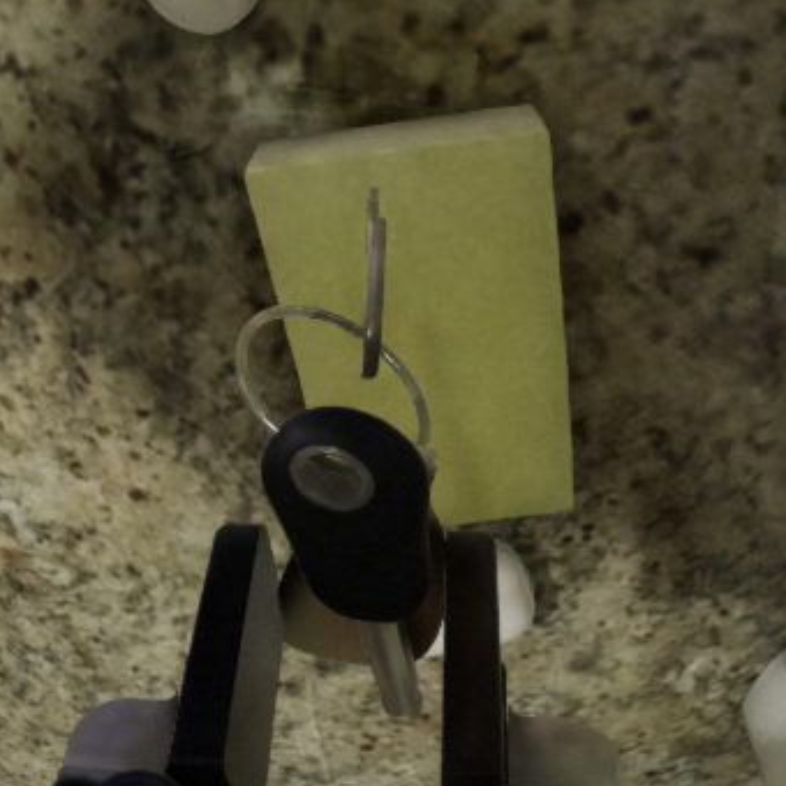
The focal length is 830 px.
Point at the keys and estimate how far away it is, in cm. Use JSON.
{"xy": [380, 588], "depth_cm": 9.6}
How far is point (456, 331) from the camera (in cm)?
20.0
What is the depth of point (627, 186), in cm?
20.1
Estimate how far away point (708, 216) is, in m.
0.206
